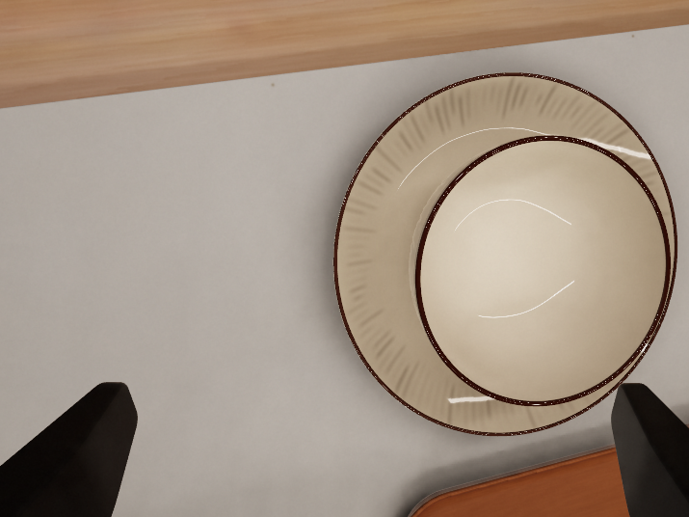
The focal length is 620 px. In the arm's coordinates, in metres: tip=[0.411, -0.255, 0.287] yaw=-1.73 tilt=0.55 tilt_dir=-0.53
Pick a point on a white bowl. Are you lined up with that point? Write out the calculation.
White bowl: at (493, 302)
Going straight down, the gripper lands at: (309, 253)
Error right in the picture ≈ 0.092 m
Error up in the picture ≈ -0.026 m
Picture right, in the arm's axes = (cos(yaw), sin(yaw)) = (cos(-1.73), sin(-1.73)) = (-0.159, -0.987)
Picture up, in the arm's axes = (-sin(yaw), cos(yaw)) = (0.987, -0.159)
Move = error right × picture right + error up × picture up = 0.092 × (-0.159, -0.987) + (-0.026) × (0.987, -0.159) = (-0.040, -0.087) m
Target = tip + move = (0.411, -0.255) + (-0.040, -0.087) = (0.371, -0.342) m
Length of the move = √((-0.040)² + (-0.087)²) = 0.096 m
Lined up (within 0.02 m)? 0.096 ≥ 0.02, so no
